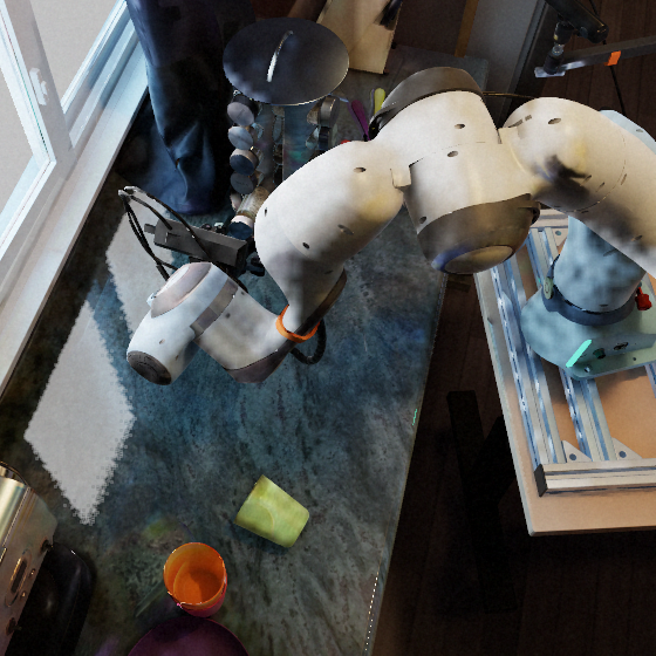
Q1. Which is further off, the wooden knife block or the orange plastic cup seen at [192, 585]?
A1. The wooden knife block

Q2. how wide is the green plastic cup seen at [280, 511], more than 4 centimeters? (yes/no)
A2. Yes

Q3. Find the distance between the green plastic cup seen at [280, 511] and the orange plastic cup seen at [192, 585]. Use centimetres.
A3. 15.1 centimeters

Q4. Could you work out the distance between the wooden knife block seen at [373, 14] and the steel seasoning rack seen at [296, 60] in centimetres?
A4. 41.1 centimeters

